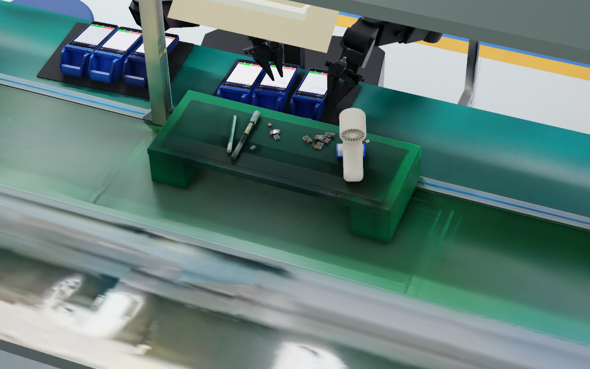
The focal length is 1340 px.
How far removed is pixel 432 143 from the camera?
3.320 meters

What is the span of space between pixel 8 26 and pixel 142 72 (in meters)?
0.463

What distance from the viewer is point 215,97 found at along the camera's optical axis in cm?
329.8

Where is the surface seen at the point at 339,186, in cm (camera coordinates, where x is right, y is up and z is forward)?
(10.1, -0.5, 305.5)

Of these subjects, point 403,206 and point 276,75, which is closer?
point 403,206

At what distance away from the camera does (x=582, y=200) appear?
316.1cm

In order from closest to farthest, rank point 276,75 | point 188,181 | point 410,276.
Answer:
1. point 410,276
2. point 188,181
3. point 276,75

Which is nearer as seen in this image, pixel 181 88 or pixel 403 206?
pixel 403 206

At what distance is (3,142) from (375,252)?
998 mm

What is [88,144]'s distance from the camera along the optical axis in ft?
10.949

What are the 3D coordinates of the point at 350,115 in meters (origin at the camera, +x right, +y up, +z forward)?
(0.127, 0.159, 3.055)

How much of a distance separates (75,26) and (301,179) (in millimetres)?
983

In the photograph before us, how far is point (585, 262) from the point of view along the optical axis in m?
3.014

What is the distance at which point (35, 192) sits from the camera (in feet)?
10.525

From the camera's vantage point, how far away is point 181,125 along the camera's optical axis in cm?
322.1

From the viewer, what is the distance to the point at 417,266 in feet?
9.878

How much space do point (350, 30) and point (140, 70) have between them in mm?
577
